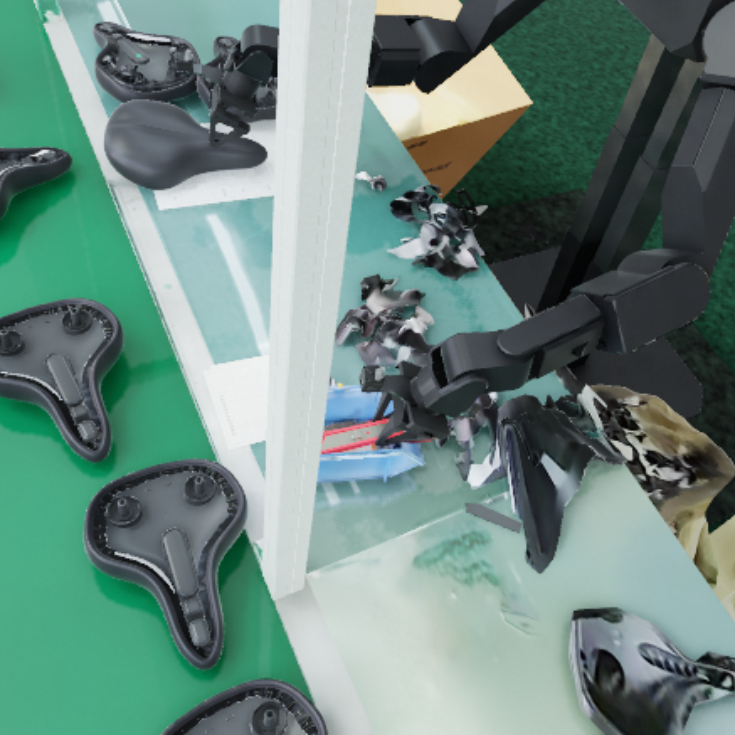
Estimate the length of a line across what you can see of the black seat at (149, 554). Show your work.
True span ≈ 15.5 cm
Endpoints: (84, 542), (218, 567)
Span in pixels = √((218 - 84)² + (567 - 542)²) = 136 px
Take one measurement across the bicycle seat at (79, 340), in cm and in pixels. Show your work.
True span ≈ 16.9 cm
Endpoints: (35, 404), (104, 306)
Span in pixels = √((104 - 35)² + (404 - 306)²) = 120 px
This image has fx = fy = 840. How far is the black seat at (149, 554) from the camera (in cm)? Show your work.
Distance = focal length · true span / span in pixels = 840 · 15.5 / 136 = 95.7 cm
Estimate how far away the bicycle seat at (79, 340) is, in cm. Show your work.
Distance = focal length · true span / span in pixels = 840 · 16.9 / 120 = 118.3 cm
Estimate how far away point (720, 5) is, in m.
1.194
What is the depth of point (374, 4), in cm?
45.1
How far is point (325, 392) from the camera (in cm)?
72.4
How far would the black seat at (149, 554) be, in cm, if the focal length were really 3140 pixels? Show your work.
Distance = focal length · true span / span in pixels = 3140 · 15.5 / 136 = 357.9 cm
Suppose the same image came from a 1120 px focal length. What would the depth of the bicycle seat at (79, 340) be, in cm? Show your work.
Distance = focal length · true span / span in pixels = 1120 · 16.9 / 120 = 157.7 cm
